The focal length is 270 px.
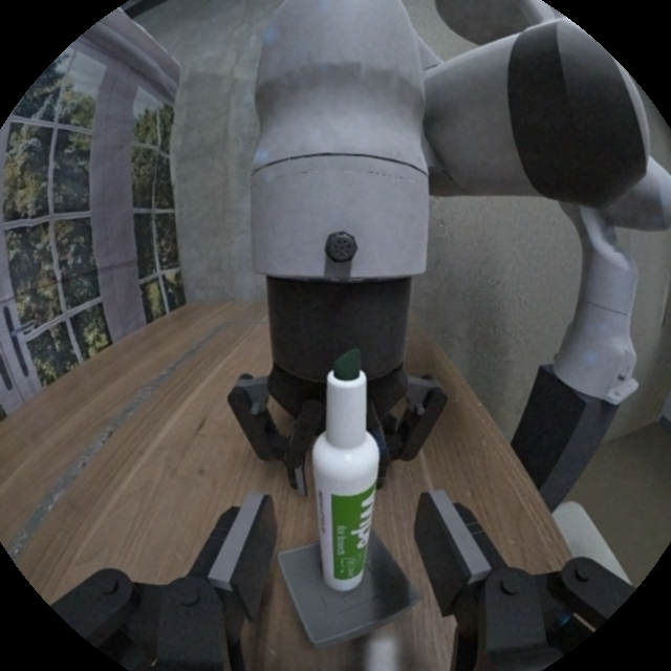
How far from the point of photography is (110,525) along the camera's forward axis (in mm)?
129

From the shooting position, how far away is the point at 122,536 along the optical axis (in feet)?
0.408

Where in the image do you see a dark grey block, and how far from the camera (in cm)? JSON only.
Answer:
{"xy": [340, 612], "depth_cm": 7.3}

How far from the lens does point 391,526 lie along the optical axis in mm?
167

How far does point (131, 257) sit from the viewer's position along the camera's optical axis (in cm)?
55.1

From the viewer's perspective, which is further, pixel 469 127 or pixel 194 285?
pixel 194 285

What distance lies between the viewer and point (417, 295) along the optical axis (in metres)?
0.823

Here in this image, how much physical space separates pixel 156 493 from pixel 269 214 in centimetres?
24.3

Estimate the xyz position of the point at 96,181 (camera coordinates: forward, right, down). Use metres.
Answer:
(0.373, -0.540, -0.348)

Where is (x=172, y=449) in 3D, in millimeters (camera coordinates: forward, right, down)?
(232, -171, 119)

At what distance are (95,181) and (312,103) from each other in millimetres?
660

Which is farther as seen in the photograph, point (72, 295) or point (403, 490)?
point (72, 295)

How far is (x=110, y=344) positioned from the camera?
19.45 inches

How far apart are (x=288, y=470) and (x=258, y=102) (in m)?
0.226

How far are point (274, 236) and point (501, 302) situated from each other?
93.6 centimetres

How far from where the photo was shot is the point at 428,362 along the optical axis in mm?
435

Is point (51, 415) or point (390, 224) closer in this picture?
point (390, 224)

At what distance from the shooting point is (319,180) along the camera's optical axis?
0.084 m
